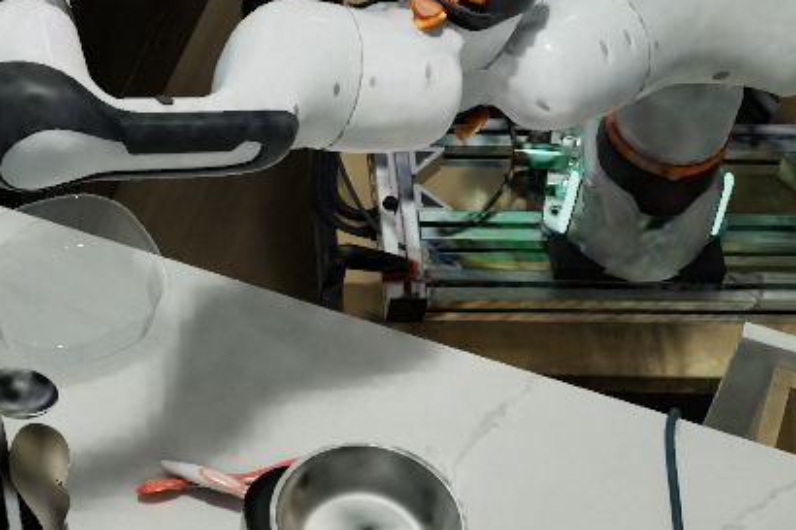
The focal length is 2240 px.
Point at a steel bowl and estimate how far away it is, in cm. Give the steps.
Pixel: (371, 505)
Edges: (269, 524), (467, 524)
Size in the image = 467 - 269 = 198 px
True size ≈ 13.5 cm
Depth = focal length * true size / size in the image = 2240 * 13.5 / 198 = 152.7 cm
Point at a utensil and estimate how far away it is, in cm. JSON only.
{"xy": [37, 441], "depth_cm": 164.7}
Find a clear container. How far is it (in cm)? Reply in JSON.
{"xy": [72, 311], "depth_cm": 197.2}
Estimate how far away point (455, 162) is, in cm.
234.8
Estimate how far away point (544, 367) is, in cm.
221.0
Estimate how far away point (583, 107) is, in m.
1.801
